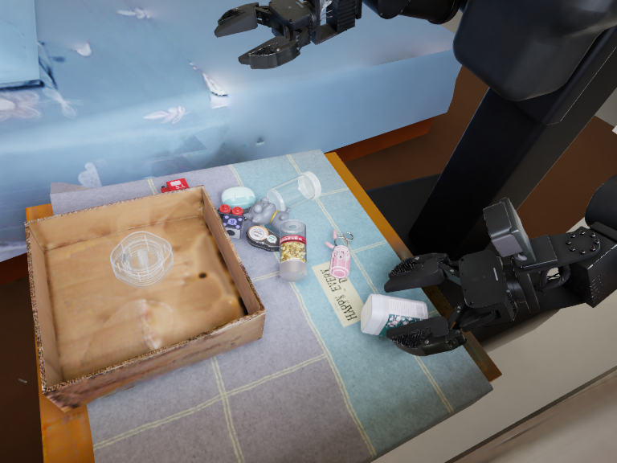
[request] distance from camera to the gray toy figurine at (x=259, y=216)? Tell me briefly.
[reply] About 659 mm from the camera.
[request] Which is at a greater distance from the camera, the clear plastic container at (x=143, y=265) or the pink small bottle keychain at (x=341, y=260)? Tell me briefly.
[reply] The pink small bottle keychain lies farther out.
[request] What's the as-the-crow-flies distance from the brown cardboard box at (x=201, y=292) to the pink small bottle keychain at (x=341, y=260)? Tell me briefly.
[reply] About 221 mm, straight-line.
[request] So how far away from us is the clear capsule jar at (x=296, y=235) in this picture? Tell me briefly.
[reply] About 618 mm.
